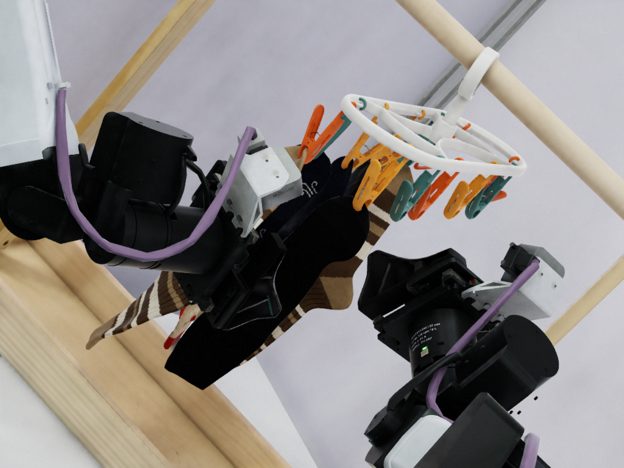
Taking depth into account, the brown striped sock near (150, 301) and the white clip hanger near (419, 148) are 0.31 m apart.
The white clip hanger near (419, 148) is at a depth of 1.20 m.
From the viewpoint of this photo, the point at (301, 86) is 1.63 m away.
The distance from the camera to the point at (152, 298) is 1.23 m.
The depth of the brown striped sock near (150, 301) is 1.23 m.
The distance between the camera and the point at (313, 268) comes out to 1.17 m.
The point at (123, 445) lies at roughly 1.25 m from the camera.
